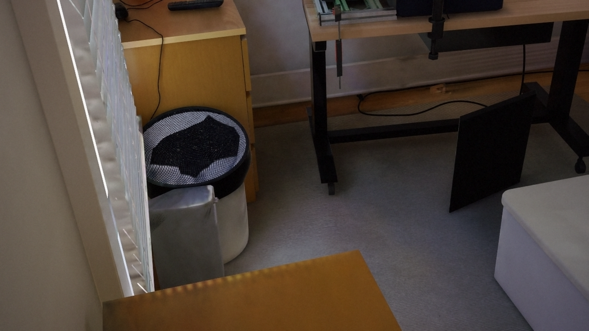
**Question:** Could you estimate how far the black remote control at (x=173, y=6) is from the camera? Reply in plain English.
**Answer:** 2.33 m, roughly.

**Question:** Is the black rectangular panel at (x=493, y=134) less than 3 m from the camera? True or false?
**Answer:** True

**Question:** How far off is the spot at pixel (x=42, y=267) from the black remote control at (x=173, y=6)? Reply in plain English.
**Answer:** Roughly 1.68 m in a straight line.

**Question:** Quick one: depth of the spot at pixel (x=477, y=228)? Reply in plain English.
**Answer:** I'd estimate 2.39 m.

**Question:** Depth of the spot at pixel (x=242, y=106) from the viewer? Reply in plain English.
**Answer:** The camera is 2.34 m from the spot at pixel (x=242, y=106).

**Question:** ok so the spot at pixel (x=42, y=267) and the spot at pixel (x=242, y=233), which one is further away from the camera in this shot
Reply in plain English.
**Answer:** The spot at pixel (x=242, y=233) is more distant.

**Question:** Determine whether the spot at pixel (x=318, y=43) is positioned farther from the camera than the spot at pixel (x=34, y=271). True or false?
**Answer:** True

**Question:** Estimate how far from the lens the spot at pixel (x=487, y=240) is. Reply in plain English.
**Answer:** About 2.33 m from the camera.

